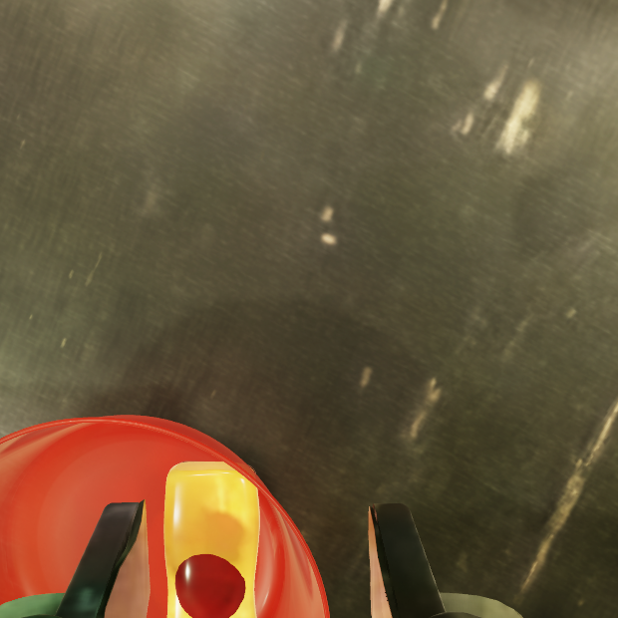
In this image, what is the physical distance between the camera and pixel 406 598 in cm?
12.6

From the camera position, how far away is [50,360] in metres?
0.269

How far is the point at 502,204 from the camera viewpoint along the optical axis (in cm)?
25.3

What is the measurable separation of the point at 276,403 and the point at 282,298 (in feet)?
0.109

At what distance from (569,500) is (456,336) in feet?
0.209

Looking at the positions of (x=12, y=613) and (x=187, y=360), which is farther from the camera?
(x=187, y=360)

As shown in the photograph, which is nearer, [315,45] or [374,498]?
[315,45]

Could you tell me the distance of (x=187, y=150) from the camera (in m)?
0.255

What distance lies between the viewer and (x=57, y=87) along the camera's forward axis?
9.96 inches

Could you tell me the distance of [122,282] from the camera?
0.263m

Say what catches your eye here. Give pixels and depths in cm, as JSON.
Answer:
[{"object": "small yellow car", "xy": [222, 562], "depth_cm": 25.9}]

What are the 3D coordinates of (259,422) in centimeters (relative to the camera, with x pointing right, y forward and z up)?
(-1.6, 26.9, -3.6)

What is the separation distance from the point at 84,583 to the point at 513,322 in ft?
0.545

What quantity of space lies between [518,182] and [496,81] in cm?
3.0

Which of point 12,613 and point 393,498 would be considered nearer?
point 12,613

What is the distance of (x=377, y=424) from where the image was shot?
267 mm

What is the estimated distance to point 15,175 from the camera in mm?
258

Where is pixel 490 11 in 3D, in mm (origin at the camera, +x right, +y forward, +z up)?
(52, 243, 85)
